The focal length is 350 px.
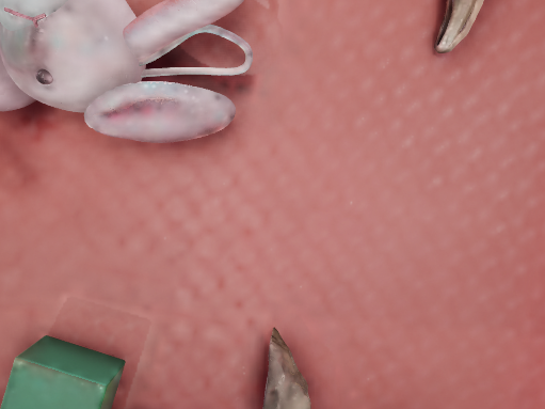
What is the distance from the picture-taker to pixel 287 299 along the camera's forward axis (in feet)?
0.392

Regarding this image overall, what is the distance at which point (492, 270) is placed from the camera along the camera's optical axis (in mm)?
118

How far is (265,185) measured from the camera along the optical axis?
0.114 meters

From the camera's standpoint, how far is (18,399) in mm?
110

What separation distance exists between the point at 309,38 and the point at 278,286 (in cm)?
8.1

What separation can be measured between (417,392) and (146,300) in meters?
0.098

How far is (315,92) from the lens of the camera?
0.109 meters

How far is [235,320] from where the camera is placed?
0.121m

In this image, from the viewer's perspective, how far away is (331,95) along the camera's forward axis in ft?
0.358

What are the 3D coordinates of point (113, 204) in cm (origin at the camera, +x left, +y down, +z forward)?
(5.2, -0.1, 11.5)

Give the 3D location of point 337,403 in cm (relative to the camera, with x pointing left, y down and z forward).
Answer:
(-2.3, 6.7, 12.5)

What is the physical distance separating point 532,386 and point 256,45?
0.487 ft

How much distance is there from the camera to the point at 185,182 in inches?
4.47

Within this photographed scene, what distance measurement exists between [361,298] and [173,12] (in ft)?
0.335

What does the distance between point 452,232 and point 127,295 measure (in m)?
0.110

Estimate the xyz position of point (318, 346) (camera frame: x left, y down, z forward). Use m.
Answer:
(-0.016, 0.047, 0.122)

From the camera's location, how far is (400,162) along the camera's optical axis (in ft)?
0.368

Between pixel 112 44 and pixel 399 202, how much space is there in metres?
0.095
